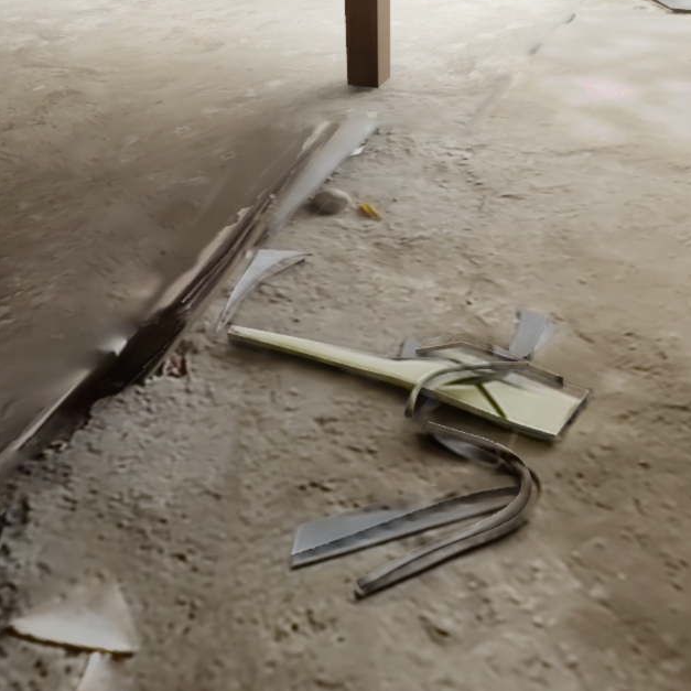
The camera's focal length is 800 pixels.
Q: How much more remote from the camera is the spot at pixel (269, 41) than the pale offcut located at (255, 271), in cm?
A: 67.2cm
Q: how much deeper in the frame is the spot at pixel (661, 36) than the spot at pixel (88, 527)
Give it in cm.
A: 83.6cm
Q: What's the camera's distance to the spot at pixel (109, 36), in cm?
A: 172.4cm
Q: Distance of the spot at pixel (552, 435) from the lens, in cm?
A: 72.9cm
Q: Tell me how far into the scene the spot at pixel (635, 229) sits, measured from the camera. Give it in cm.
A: 98.7cm
